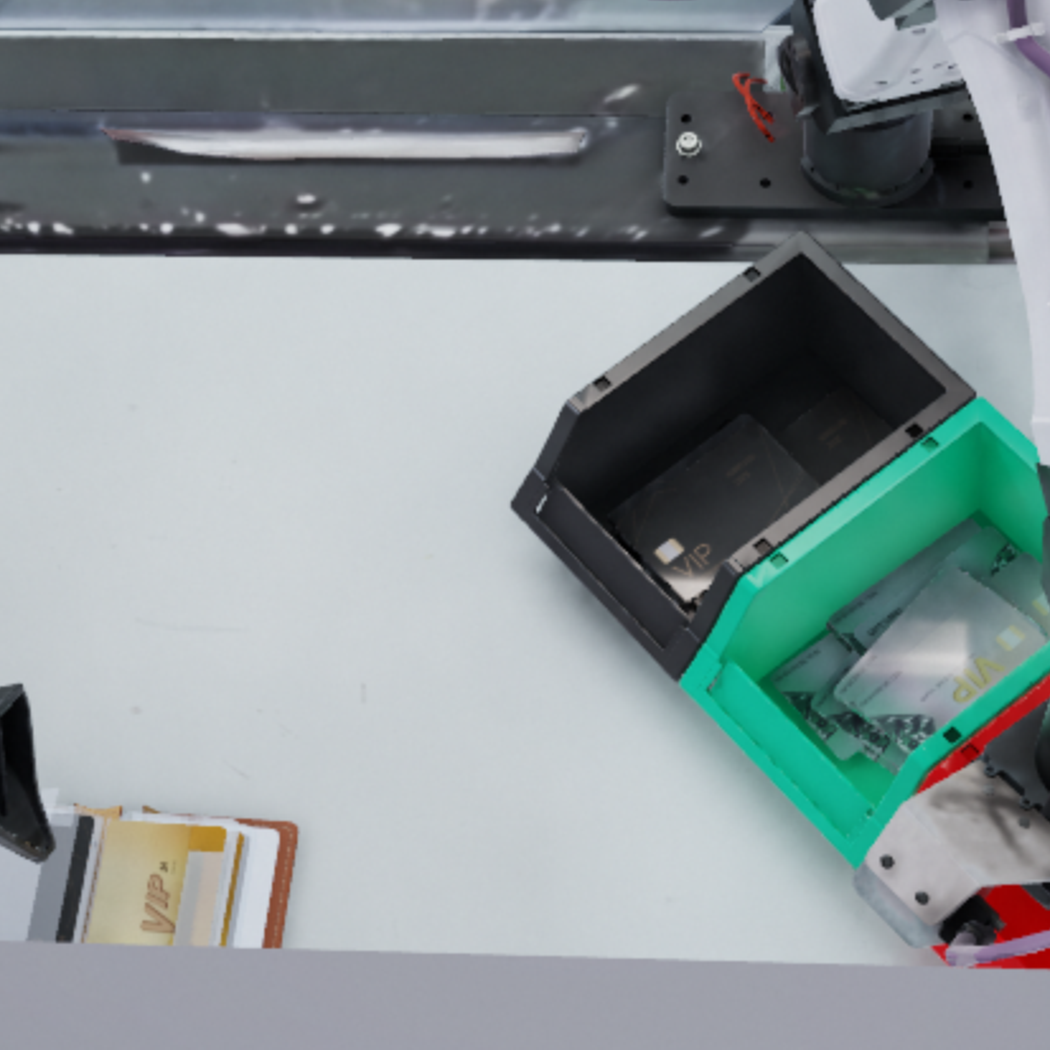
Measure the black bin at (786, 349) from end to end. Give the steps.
Physical size ≈ 18.6 cm
Endpoints: (579, 580), (877, 299)
Apparent size = √((877 - 579)² + (580 - 299)²) = 410 px
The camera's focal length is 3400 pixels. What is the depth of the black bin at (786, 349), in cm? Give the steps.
Distance = focal length · physical size / apparent size = 3400 · 18.6 / 410 = 154.2 cm
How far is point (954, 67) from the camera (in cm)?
149.7
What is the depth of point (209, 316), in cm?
166.7
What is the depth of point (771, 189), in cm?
166.5
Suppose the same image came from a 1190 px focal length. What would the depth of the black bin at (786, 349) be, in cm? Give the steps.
Distance = focal length · physical size / apparent size = 1190 · 18.6 / 410 = 54.0 cm
